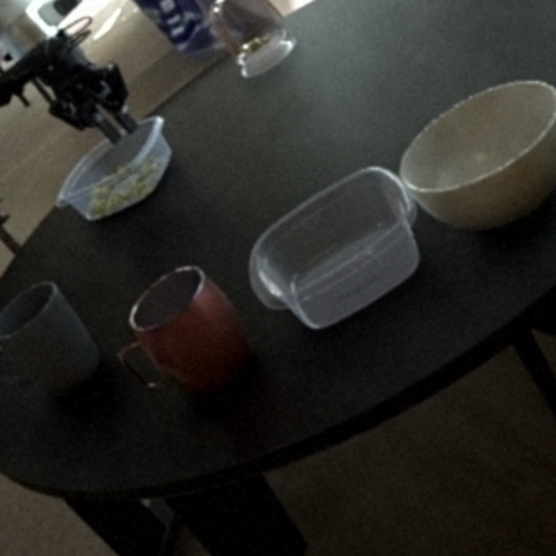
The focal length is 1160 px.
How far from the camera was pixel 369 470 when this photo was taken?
2123 mm

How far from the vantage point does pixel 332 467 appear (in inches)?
86.07

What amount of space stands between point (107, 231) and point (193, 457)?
1.978 ft

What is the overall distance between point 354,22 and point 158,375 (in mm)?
717

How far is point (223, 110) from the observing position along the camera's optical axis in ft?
5.644

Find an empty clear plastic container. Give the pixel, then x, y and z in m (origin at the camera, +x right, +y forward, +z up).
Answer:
[346,233], at (0.070, 1.213, 0.047)

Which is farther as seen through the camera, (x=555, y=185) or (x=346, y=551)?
(x=346, y=551)

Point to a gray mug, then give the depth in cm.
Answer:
(67,369), 126.7 cm

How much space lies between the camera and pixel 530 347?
6.056ft

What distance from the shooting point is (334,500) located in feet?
6.932

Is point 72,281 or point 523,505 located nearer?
point 72,281

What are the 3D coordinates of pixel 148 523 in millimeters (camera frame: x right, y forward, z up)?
(-238, 2134, -449)

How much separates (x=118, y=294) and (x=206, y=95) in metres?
0.498

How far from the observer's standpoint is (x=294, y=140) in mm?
1494

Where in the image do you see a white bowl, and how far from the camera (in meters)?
[478, 153], 1.151 meters

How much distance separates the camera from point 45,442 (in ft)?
4.081

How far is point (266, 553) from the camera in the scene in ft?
3.902

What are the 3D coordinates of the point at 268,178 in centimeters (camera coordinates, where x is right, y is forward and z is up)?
(-1.3, 144.9, 12.4)

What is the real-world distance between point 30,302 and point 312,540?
0.931 metres

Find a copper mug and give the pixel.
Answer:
(204, 331)

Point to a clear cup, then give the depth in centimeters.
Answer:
[251, 35], 172.0 centimeters
